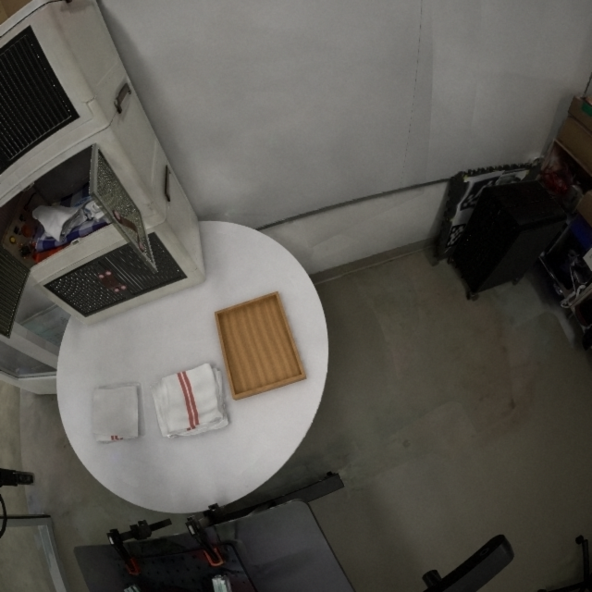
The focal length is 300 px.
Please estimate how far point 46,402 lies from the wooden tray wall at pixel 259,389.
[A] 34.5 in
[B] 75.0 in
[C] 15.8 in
B
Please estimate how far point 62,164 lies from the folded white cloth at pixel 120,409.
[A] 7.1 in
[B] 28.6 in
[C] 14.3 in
B
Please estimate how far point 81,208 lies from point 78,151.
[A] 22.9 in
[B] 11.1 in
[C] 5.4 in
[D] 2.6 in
B
